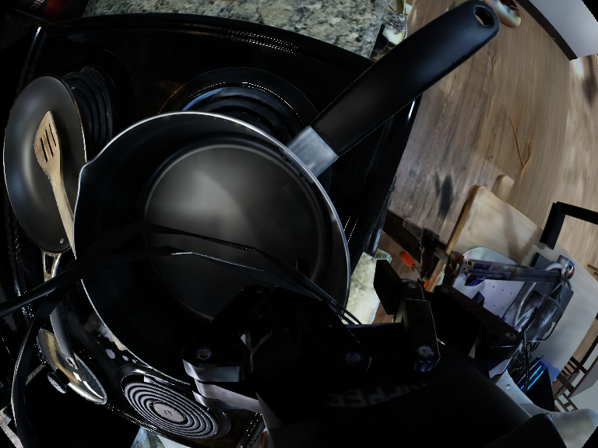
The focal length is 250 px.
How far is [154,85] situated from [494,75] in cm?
166.7

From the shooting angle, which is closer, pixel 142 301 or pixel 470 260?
pixel 142 301

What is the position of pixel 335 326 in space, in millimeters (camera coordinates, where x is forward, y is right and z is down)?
(84, 13, 37)

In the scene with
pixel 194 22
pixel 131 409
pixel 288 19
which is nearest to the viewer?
pixel 194 22

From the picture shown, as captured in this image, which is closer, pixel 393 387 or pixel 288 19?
pixel 393 387

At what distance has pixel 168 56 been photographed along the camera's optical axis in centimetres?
19.4

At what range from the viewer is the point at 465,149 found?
42.43 inches

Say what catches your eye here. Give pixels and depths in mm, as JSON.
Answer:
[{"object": "wooden utensil", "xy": [53, 155], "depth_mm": 181}, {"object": "stove burner coil", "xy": [218, 104], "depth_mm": 201}]

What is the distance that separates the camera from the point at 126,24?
17.3cm

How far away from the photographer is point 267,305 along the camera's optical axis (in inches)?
4.46

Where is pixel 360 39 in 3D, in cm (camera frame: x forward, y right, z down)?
(23.7, 7.5, -22.4)

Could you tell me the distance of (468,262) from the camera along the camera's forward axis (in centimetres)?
38.1

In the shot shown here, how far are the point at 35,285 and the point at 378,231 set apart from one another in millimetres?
618

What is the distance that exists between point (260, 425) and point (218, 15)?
2.023 feet

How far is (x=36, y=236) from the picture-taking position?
198 mm

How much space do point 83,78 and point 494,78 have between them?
5.703ft

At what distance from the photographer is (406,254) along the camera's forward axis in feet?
1.85

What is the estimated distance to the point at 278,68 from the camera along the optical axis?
20.2cm
